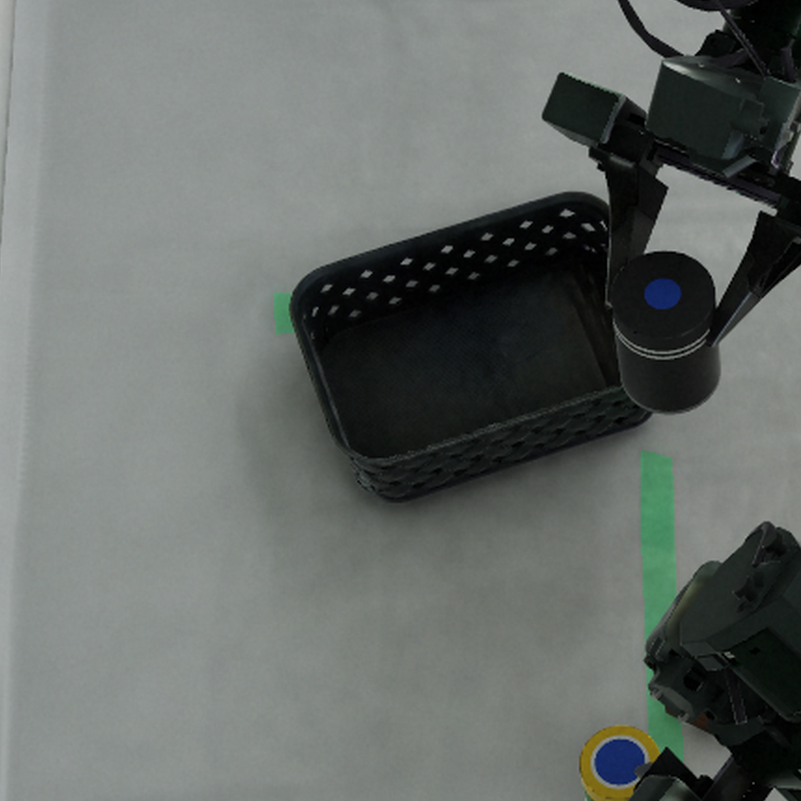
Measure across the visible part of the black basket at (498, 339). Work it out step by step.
Physical span ≈ 14.5 cm
Opposite edges: (439, 229), (515, 465)
Span in pixels = √((515 − 439)² + (465 − 229)²) = 248 px
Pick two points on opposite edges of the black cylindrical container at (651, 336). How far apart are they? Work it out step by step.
Physical span ≈ 4.8 cm
Opposite edges: (615, 336), (709, 329)
Span in pixels = √((709 − 615)² + (336 − 329)²) = 94 px
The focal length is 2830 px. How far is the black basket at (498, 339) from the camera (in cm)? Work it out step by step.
Depth = focal length × physical span / span in pixels = 2830 × 14.5 / 248 = 165.5 cm
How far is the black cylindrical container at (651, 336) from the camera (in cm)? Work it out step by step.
Depth = focal length × physical span / span in pixels = 2830 × 4.8 / 94 = 144.5 cm
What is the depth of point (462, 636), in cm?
157.1
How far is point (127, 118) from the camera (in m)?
1.747
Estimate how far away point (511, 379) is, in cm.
164.8
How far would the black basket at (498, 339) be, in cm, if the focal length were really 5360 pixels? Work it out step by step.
Depth = focal length × physical span / span in pixels = 5360 × 14.5 / 248 = 313.4 cm
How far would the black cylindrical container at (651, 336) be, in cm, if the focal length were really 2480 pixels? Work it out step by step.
Depth = focal length × physical span / span in pixels = 2480 × 4.8 / 94 = 126.6 cm
